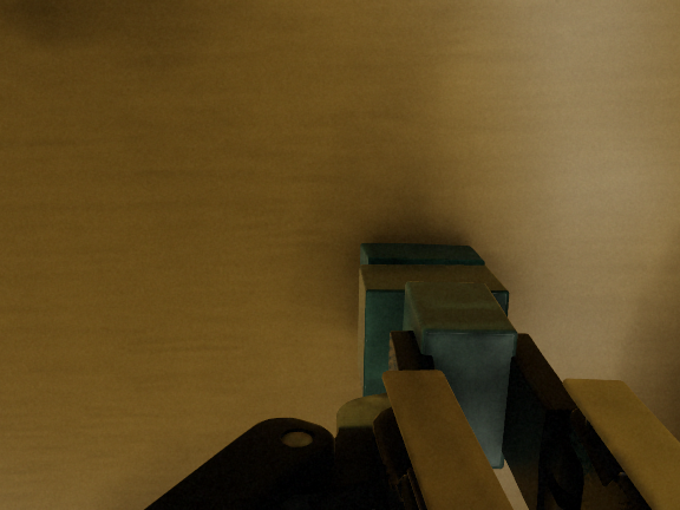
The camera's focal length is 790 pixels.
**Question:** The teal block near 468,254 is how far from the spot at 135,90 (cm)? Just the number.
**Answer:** 11.2

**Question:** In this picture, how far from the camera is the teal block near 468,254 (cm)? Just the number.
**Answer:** 23.6

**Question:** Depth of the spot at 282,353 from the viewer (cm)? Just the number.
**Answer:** 26.2

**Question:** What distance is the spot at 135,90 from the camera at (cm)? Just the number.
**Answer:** 23.9

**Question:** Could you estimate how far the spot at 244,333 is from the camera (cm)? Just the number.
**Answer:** 26.0

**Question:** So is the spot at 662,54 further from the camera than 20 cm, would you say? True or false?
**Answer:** True

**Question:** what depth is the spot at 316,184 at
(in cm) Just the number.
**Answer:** 24.7

